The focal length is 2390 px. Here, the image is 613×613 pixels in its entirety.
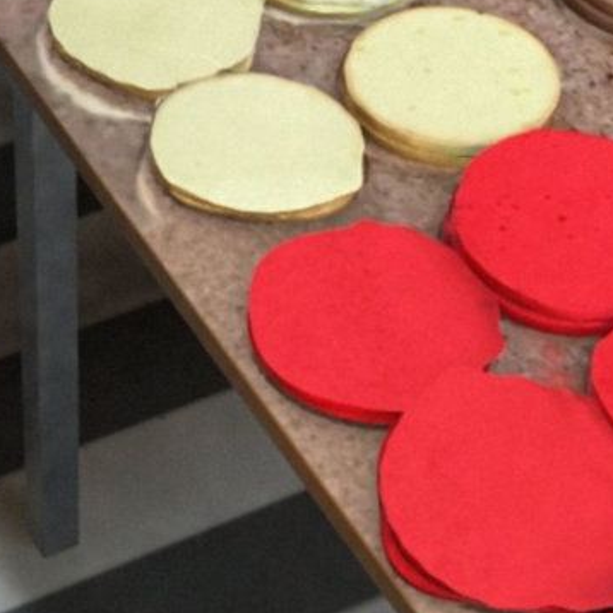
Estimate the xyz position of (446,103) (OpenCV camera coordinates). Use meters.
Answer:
(0.092, -0.134, 1.578)

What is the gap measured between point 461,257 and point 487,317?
0.052m

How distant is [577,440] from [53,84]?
1.471ft

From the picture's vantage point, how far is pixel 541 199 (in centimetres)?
151.5

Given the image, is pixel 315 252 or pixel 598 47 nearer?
pixel 315 252

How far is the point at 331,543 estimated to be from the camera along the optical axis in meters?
2.378

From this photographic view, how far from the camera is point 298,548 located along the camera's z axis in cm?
237.2

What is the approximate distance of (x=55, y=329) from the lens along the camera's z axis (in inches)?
83.29

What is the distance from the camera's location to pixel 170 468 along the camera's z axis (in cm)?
243.2

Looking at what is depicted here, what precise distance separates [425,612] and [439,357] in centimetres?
17.5

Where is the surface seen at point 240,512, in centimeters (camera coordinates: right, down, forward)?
(-6.6, 20.5, 239.8)

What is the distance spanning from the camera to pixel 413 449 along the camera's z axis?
1.384m

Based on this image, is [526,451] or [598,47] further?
[598,47]

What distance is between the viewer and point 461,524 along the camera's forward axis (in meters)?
1.350

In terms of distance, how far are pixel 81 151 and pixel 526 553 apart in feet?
1.384

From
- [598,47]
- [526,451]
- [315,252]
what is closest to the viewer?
[526,451]

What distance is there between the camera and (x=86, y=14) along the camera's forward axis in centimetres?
163.5
